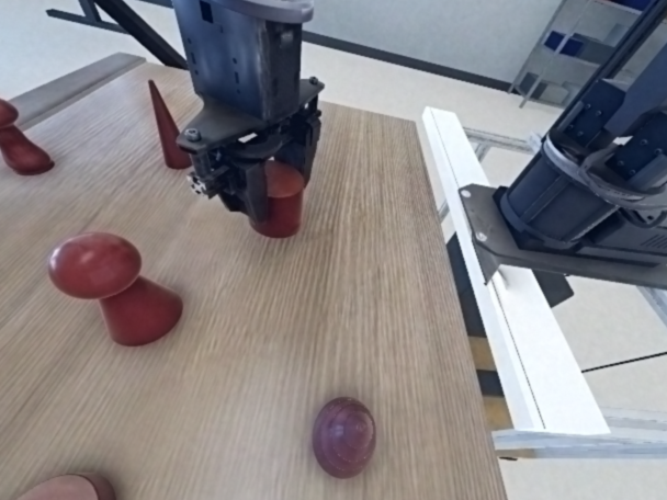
- Where along the depth axis is the maroon cone at (184, 160), counting from the camera?
Options: 39.6 centimetres | 25.8 centimetres
- 25.8 centimetres
- Please report the distance between the lens and the point at (110, 101).
Options: 15.8 centimetres | 8.0 centimetres | 4.0 centimetres | 31.4 centimetres
- 31.4 centimetres
- I'd like the distance from the camera to the point at (275, 6).
Options: 14.3 centimetres | 8.9 centimetres | 5.5 centimetres | 3.4 centimetres
- 8.9 centimetres
- which of the point at (402, 200) and the point at (298, 459) does the camera see from farther away
Options: the point at (402, 200) | the point at (298, 459)
- the point at (402, 200)
